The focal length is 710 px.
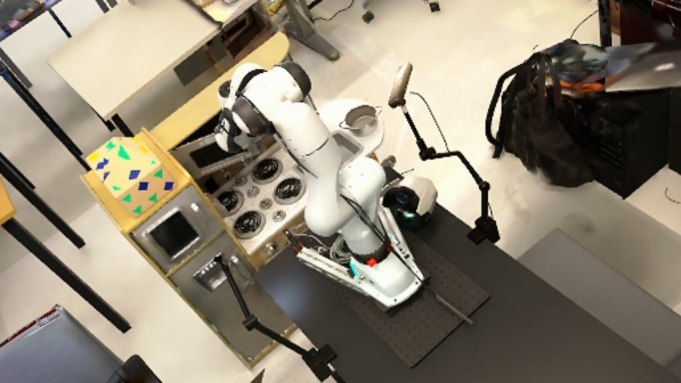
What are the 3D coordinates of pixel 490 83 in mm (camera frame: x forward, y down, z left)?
(3553, -538, -742)

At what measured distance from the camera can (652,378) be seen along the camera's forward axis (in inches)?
68.10

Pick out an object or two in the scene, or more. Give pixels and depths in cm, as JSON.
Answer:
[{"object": "toy kitchen door", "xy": [182, 216], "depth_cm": 230.9}, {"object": "laptop", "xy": [644, 67], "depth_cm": 267.8}, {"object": "bag", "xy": [551, 148], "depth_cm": 286.5}, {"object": "large colorful block", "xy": [150, 184], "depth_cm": 218.9}]

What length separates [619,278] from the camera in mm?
2267

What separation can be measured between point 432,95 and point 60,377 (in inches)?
89.14

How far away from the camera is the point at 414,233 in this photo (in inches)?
87.70

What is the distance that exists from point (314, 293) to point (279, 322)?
0.74 metres

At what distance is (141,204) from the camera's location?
7.237 feet

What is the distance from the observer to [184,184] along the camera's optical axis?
2257 mm

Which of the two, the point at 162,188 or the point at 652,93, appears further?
the point at 652,93

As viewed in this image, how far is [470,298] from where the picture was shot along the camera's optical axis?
200.7cm

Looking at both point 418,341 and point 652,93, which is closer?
point 418,341

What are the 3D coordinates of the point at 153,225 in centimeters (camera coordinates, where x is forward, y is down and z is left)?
(225.3, 10.9, 59.9)

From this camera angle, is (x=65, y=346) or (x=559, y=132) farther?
(x=559, y=132)

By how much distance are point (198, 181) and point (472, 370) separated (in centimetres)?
137.4

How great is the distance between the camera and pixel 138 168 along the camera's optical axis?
85.09 inches

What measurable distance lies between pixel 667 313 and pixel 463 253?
0.64 meters

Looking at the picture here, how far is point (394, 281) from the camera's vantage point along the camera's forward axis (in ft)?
6.56
